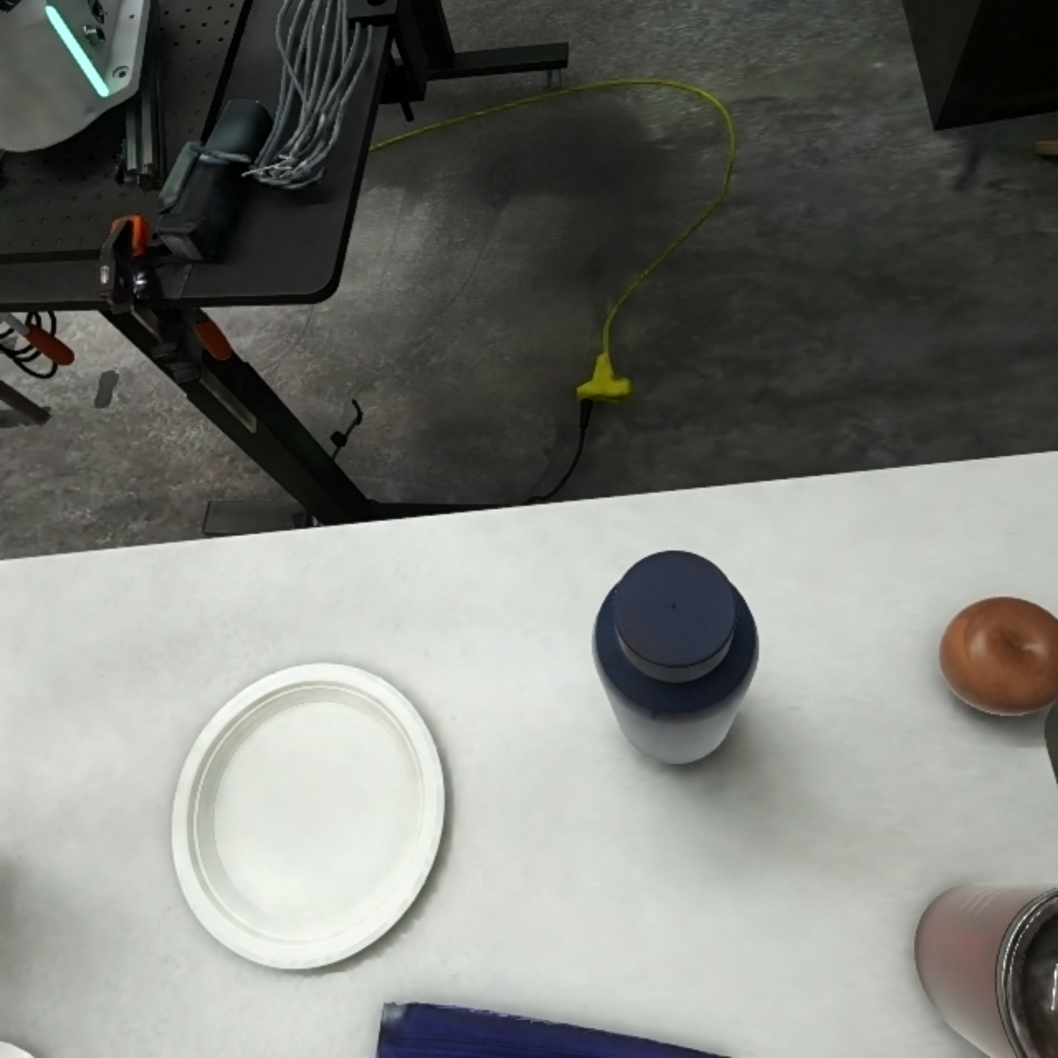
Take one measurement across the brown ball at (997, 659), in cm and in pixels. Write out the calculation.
Actual size ≈ 6.3 cm
Endpoints: (997, 597), (997, 713)
Apparent size = 713 - 597 = 116 px
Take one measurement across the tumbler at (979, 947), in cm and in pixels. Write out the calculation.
Actual size ≈ 7.2 cm
Endpoints: (963, 1037), (992, 883)
Apparent size = √((992 - 963)² + (1037 - 883)²) = 157 px
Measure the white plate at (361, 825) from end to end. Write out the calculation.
Actual size ≈ 17.9 cm
Endpoints: (308, 664), (308, 968)
Apparent size = 968 - 664 = 304 px
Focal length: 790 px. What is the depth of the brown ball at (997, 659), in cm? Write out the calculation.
Depth = focal length · actual size / apparent size = 790 · 6.3 / 116 = 42.9 cm
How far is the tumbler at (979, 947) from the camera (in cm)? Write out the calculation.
Depth = focal length · actual size / apparent size = 790 · 7.2 / 157 = 36.2 cm
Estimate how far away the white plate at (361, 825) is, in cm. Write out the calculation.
Depth = focal length · actual size / apparent size = 790 · 17.9 / 304 = 46.5 cm
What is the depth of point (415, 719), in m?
0.504
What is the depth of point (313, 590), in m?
0.567
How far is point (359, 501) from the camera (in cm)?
142.3
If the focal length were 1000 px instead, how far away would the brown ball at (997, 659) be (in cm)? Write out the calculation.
Depth = focal length · actual size / apparent size = 1000 · 6.3 / 116 = 54.3 cm
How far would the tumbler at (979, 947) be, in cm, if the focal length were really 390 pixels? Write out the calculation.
Depth = focal length · actual size / apparent size = 390 · 7.2 / 157 = 17.9 cm
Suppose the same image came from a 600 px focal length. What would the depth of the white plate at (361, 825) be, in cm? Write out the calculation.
Depth = focal length · actual size / apparent size = 600 · 17.9 / 304 = 35.3 cm
